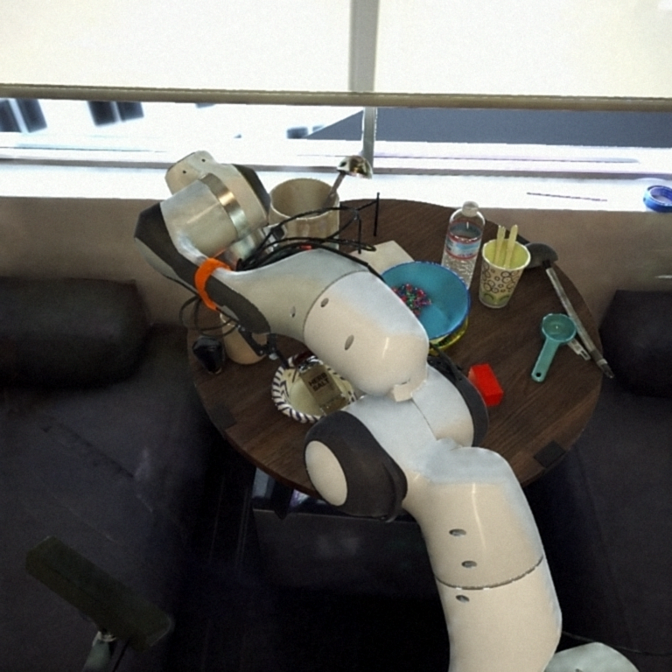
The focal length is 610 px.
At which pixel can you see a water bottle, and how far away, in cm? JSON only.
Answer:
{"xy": [462, 238], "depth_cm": 110.4}

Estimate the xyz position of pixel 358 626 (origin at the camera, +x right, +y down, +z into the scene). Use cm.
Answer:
(6.4, 83.3, 176.4)

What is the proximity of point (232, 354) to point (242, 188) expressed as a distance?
369mm

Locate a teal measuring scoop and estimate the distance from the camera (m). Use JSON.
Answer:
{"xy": [552, 330], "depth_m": 1.146}

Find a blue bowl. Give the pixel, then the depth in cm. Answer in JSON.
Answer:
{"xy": [433, 283], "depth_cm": 113.0}

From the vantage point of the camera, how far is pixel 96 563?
1.515 metres

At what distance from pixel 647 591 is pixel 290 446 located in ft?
3.422

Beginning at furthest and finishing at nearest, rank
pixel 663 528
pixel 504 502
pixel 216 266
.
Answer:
pixel 663 528, pixel 216 266, pixel 504 502

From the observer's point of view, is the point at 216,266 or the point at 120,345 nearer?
the point at 216,266

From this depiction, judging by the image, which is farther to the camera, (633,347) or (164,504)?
(633,347)

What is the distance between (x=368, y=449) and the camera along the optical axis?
582mm

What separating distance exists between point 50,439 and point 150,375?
33.1cm

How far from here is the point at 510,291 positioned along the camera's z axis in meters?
1.160

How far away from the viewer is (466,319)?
1078 mm

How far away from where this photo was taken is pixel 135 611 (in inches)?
24.77

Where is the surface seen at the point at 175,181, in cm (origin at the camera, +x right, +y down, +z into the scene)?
(-22.4, -21.5, 85.5)

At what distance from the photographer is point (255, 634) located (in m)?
1.746

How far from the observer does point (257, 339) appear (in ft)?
3.434

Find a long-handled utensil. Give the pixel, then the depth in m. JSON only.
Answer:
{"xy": [542, 256], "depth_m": 1.195}

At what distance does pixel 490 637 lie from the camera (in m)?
0.560

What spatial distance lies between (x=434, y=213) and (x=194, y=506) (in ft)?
3.774
